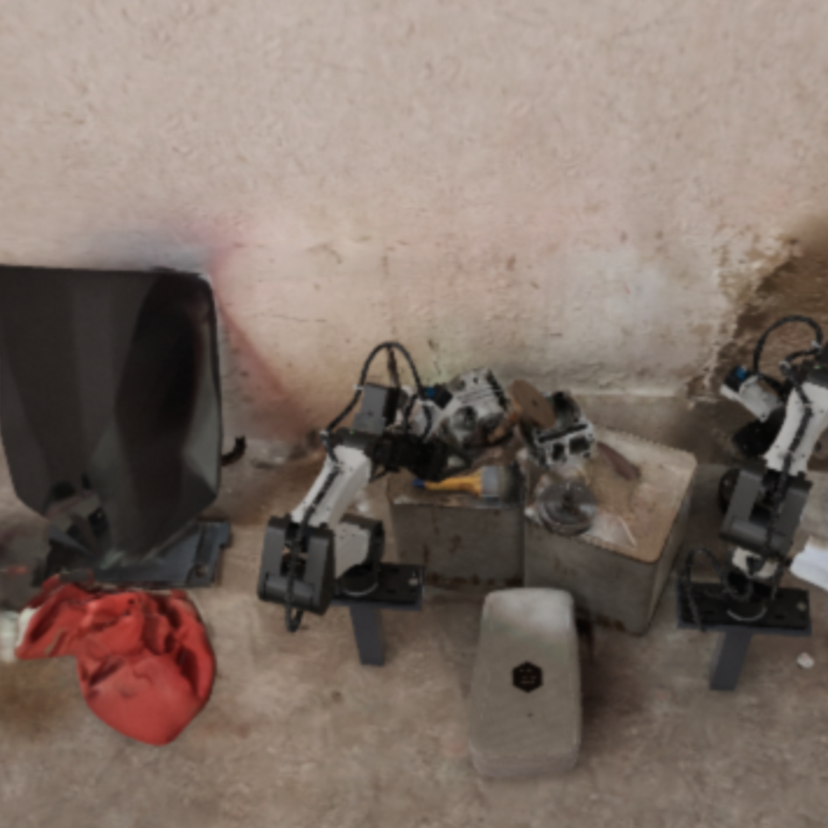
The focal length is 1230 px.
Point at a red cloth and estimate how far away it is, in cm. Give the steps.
Location: (152, 689)
Endpoints: (84, 699), (164, 590)
Size in the image = √((164 − 84)² + (699 − 590)²) = 135 px
Actual size ≈ 24.2 cm
Distance from the camera = focal length × actual size ÷ size in the image = 1230 × 24.2 ÷ 135 = 220.5 cm
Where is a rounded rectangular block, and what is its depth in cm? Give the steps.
Location: (518, 710)
Endpoints: (525, 588), (525, 776)
Size in the image = 776 − 588 = 188 px
Actual size ≈ 32.3 cm
Distance from the camera = focal length × actual size ÷ size in the image = 1230 × 32.3 ÷ 188 = 211.3 cm
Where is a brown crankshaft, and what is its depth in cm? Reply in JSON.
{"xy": [518, 395], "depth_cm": 206.5}
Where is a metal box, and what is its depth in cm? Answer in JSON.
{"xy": [649, 535], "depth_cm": 206.2}
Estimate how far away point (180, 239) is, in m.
2.108
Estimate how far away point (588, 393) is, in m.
2.321
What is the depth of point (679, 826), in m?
2.024
